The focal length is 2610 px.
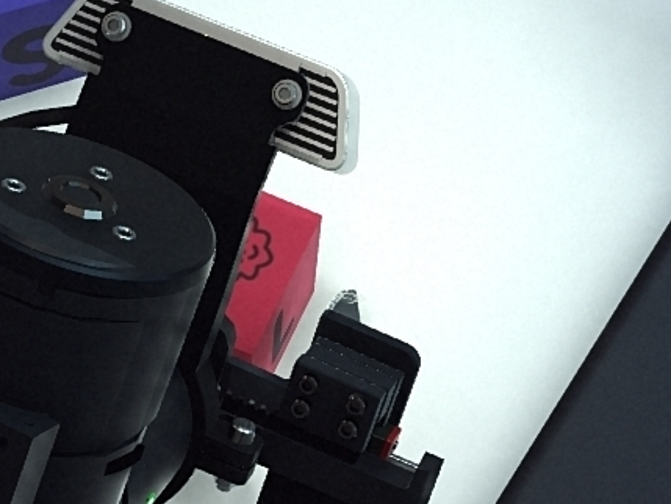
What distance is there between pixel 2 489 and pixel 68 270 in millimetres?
48

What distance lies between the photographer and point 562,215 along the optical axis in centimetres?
80.9

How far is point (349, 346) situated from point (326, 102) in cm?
7.2

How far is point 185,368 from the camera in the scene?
0.639m

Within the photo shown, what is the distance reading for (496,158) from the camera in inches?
32.18

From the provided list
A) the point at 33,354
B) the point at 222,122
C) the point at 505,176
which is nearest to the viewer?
the point at 33,354

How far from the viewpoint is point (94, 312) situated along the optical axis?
20.68 inches

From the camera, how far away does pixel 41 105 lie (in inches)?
32.18

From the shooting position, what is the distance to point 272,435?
65.6 cm

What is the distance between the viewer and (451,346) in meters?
0.787

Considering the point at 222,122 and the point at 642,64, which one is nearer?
the point at 222,122

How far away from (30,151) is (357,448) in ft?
0.454

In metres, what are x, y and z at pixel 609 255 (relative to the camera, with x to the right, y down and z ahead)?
(0.084, 0.001, 0.804)

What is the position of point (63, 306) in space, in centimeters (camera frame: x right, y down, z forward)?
(-5.5, 1.1, 52.3)

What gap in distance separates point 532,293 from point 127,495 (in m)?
0.227

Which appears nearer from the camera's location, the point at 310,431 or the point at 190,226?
the point at 190,226

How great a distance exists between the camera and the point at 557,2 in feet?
2.774

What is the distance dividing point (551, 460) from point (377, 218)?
10.4cm

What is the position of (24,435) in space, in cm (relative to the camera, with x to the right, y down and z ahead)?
(-6.3, 3.7, 52.5)

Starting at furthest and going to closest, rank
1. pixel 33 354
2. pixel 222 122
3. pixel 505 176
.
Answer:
pixel 505 176, pixel 222 122, pixel 33 354

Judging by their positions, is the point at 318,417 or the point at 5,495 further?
the point at 318,417

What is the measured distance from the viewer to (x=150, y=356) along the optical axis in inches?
21.39

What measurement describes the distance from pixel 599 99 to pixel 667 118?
0.072ft
